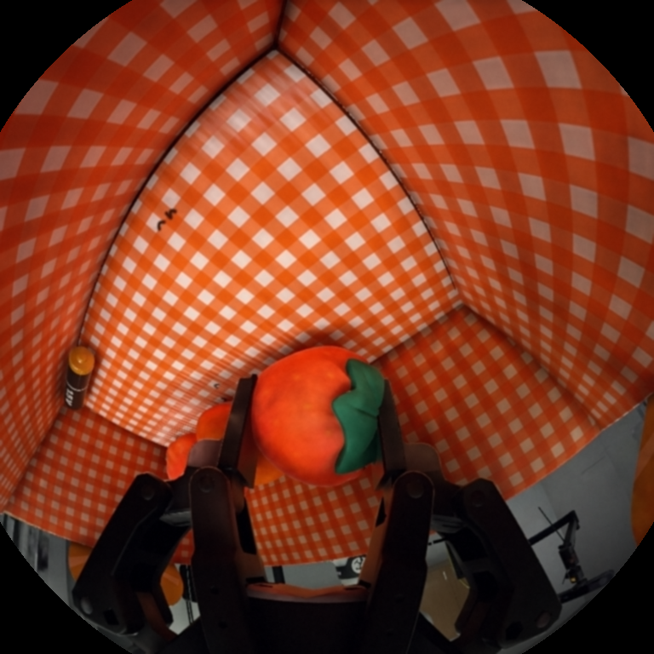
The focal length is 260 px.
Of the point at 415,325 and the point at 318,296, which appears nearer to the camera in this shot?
the point at 318,296

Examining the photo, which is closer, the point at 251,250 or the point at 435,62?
the point at 435,62

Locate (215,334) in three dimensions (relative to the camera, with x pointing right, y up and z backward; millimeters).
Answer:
(-46, -3, -101)

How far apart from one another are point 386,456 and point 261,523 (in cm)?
12.7

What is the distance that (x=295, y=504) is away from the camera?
128mm

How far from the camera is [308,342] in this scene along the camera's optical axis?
113 millimetres

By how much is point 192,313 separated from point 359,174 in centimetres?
7.7

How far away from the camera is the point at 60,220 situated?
0.105 ft

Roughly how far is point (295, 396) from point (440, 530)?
66 millimetres

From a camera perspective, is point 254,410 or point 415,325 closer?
point 254,410

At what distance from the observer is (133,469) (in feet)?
0.41

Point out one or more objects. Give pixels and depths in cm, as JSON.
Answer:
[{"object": "battery", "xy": [82, 375], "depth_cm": 8.4}, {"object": "orange-red plush tomato", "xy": [301, 393], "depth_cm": 7.5}]

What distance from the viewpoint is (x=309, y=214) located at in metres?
0.07

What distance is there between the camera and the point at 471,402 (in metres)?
0.10

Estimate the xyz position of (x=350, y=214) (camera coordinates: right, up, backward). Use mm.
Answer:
(7, 35, -75)

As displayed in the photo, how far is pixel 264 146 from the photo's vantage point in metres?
0.06

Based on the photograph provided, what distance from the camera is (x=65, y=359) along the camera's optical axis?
0.08m

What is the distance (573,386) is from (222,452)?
124mm
